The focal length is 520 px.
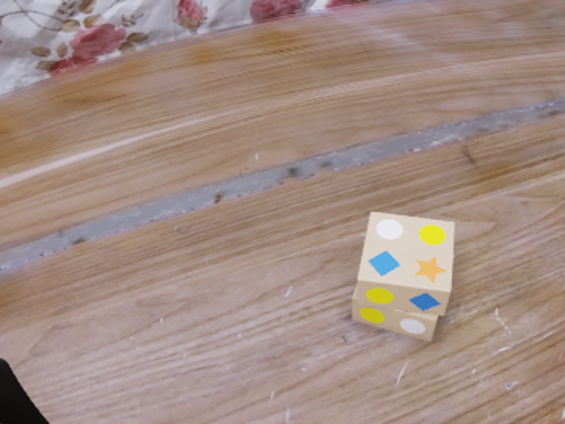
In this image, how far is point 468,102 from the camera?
0.45 meters

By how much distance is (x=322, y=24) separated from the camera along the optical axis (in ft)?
1.87

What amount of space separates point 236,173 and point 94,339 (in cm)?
16.6

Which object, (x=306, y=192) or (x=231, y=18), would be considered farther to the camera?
(x=231, y=18)

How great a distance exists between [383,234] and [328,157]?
13.6cm

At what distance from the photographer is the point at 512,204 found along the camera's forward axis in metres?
0.36

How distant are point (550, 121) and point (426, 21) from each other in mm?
212

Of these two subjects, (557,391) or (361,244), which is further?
(361,244)

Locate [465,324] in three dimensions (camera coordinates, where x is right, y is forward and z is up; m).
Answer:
(0.109, 0.295, -0.067)

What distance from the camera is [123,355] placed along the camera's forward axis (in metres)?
0.30

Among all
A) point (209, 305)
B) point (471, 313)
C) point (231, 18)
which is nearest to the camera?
point (471, 313)

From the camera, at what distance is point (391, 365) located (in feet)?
0.93

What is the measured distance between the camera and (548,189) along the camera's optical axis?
364mm

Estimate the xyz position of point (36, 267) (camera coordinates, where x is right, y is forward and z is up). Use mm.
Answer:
(-185, 362, -39)

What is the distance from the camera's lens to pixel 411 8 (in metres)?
0.59

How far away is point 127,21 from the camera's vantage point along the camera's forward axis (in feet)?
1.74

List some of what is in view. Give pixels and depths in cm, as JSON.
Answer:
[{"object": "puzzle cube", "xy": [413, 283], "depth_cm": 26.1}]

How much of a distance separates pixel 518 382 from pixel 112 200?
1.048ft
